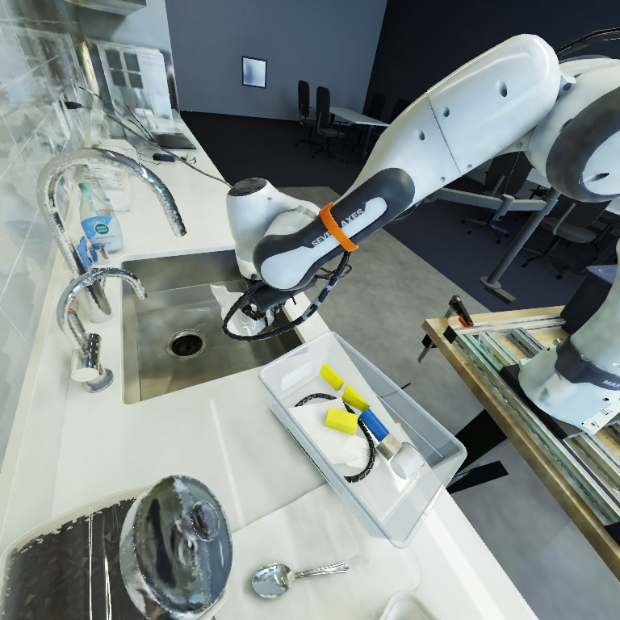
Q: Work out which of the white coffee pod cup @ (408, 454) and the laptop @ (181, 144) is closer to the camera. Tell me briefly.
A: The white coffee pod cup is closer.
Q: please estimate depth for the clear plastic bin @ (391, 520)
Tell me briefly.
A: It's roughly 0.452 m from the lens.
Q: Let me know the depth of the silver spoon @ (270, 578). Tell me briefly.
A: 0.386 m or so.
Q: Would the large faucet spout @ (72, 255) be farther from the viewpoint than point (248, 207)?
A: yes
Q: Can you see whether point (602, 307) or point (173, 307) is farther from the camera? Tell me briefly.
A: Point (173, 307) is further.
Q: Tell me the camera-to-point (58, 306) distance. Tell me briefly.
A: It's about 0.439 m away.
